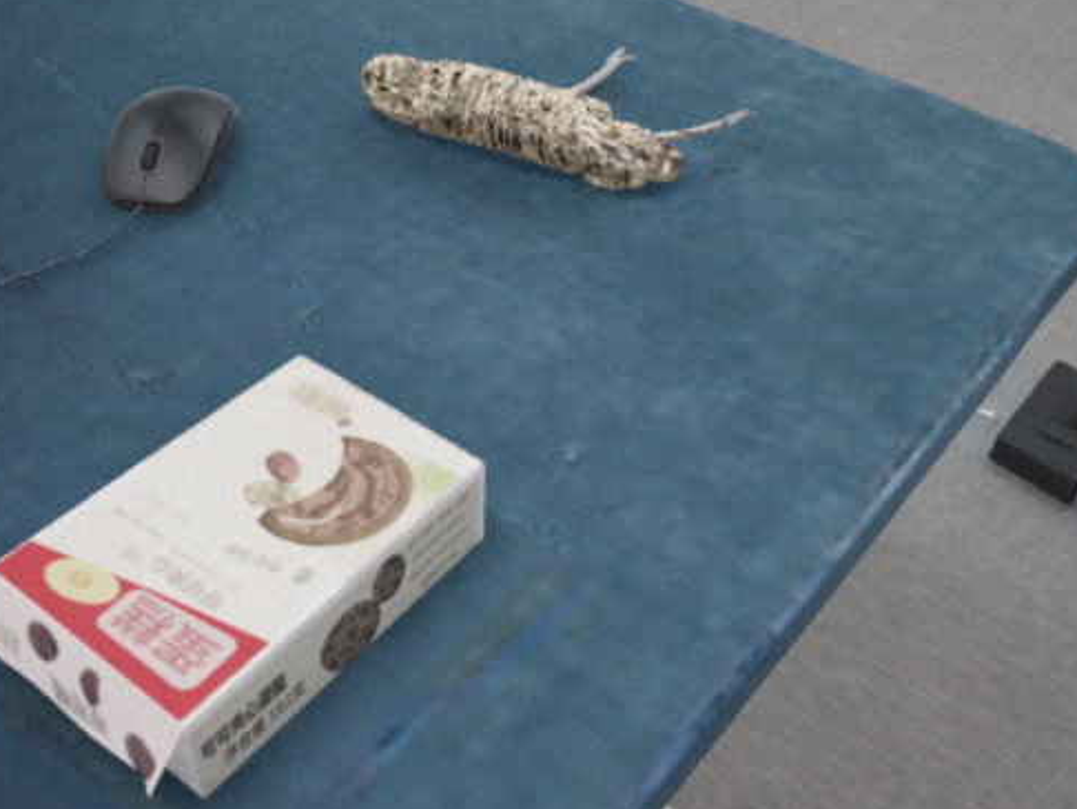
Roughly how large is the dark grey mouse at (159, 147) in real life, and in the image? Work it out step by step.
Real size ≈ 6.1 cm
Edge pixels: (111, 132), (219, 167)
Size in the image = √((219 − 111)² + (167 − 132)²) = 114 px
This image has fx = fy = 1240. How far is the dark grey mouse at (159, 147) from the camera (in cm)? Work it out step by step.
Depth = focal length × real size / size in the image = 1240 × 6.1 / 114 = 66.4 cm
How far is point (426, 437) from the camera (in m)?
0.486
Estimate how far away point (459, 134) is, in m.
0.702
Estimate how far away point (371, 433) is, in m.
0.486
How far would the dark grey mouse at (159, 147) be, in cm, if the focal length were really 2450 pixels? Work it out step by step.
Depth = focal length × real size / size in the image = 2450 × 6.1 / 114 = 131.1 cm
